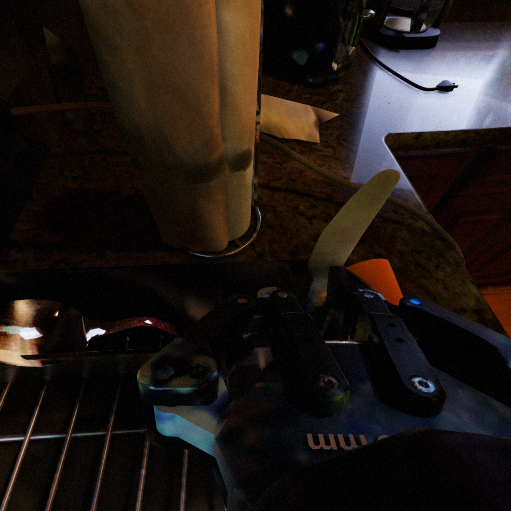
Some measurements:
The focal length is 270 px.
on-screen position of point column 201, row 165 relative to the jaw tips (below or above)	Above.
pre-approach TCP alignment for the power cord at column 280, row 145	0 millimeters to the left / 88 millimeters up.
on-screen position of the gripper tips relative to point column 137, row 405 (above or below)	Above.
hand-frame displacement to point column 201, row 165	86 millimeters to the left / 66 millimeters up / 117 millimeters forward.
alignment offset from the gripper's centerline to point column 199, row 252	110 millimeters to the left / 47 millimeters down.
